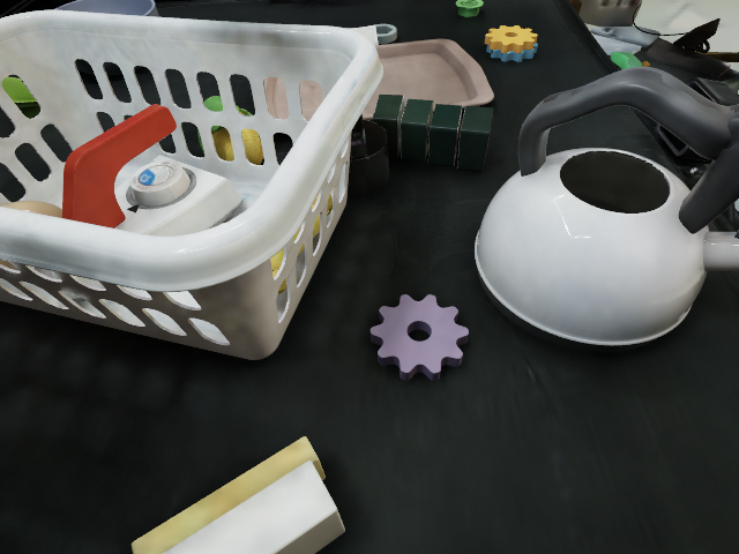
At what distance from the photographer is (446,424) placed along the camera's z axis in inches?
8.72

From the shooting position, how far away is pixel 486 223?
26.0 cm

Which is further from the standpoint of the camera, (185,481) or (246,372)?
(246,372)

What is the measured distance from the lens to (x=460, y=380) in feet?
0.777

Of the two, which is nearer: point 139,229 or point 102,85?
point 139,229

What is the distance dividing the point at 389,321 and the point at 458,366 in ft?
0.148

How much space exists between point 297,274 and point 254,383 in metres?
0.076

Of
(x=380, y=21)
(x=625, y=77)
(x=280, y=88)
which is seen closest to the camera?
(x=625, y=77)

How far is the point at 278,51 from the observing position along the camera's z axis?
275mm

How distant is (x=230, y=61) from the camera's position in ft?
0.946

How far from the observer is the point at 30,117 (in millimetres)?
435

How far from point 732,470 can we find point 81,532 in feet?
0.959

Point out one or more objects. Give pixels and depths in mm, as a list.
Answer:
- white basket [230, 292]: 186 mm
- green rectangular block [443, 130]: 334 mm
- toy kettle without lid [636, 241]: 208 mm
- purple gear [430, 361]: 234 mm

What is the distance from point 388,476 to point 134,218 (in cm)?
22.2

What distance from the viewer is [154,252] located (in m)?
0.147

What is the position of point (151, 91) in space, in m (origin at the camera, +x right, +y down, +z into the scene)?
(-0.231, -0.197, 0.474)

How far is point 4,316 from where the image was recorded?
28.1cm

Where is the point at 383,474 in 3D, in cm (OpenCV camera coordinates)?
(0.7, 9.2, 20.7)
